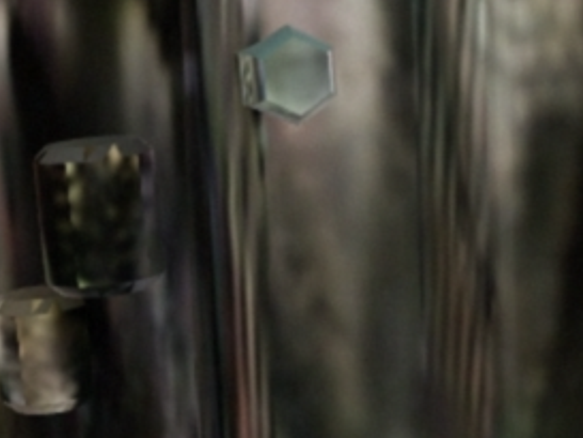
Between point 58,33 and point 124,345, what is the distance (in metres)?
0.05

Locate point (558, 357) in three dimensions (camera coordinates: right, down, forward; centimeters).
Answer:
(3.3, 1.7, 20.0)

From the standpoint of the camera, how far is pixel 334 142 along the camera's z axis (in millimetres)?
203

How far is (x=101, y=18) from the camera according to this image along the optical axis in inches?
9.24

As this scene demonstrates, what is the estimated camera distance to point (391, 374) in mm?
207

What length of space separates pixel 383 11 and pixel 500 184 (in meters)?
0.03

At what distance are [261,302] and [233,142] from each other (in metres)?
0.02

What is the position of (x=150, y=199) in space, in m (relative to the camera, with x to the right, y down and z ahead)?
(-0.020, -0.003, 0.228)

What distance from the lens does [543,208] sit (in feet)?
0.65

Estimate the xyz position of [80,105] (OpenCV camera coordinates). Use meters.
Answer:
(-0.032, -0.017, 0.240)

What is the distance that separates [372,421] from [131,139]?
0.05 m

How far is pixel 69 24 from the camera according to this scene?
239 mm

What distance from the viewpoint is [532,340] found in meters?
0.20

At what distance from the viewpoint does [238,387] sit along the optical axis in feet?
0.70

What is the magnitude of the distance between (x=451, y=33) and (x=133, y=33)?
2.19 inches

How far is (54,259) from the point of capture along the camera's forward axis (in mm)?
227

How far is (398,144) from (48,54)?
0.224 feet

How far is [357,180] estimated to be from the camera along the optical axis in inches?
8.02
